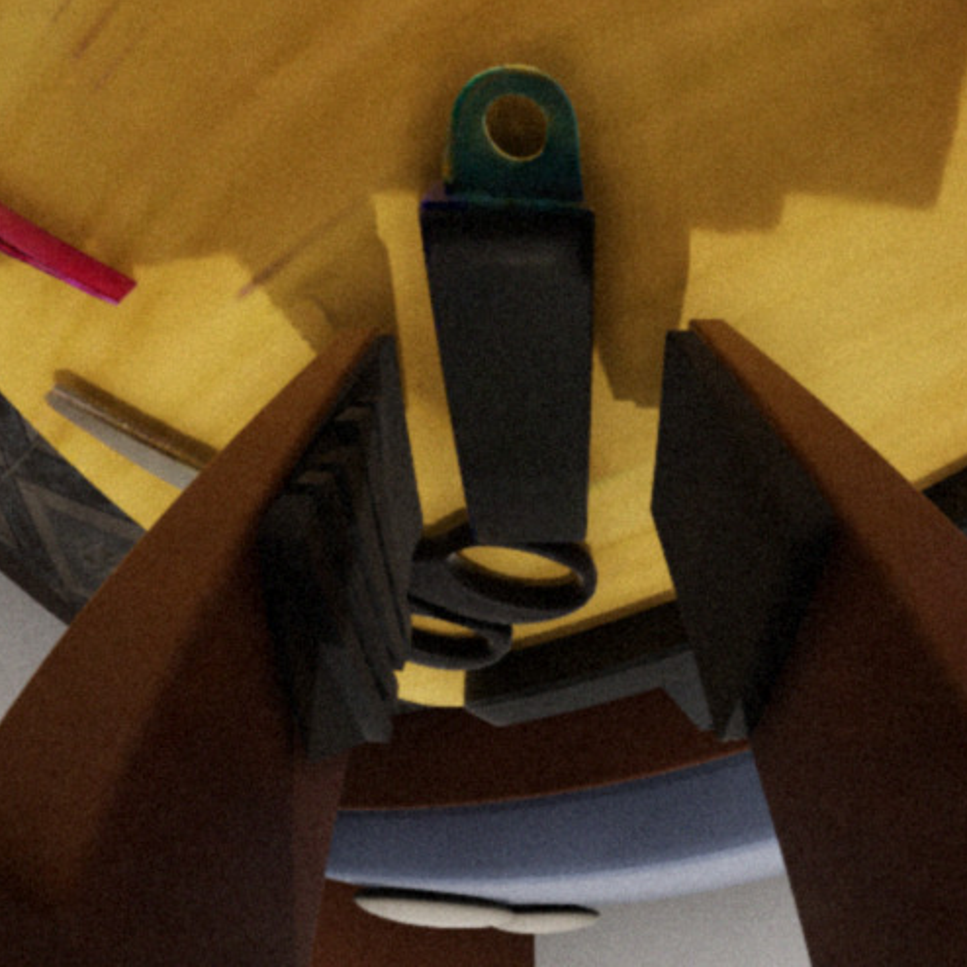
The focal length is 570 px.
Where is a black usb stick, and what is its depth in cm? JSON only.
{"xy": [531, 372], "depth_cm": 6.8}
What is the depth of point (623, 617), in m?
0.12
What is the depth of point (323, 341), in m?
0.07
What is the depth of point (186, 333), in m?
0.07
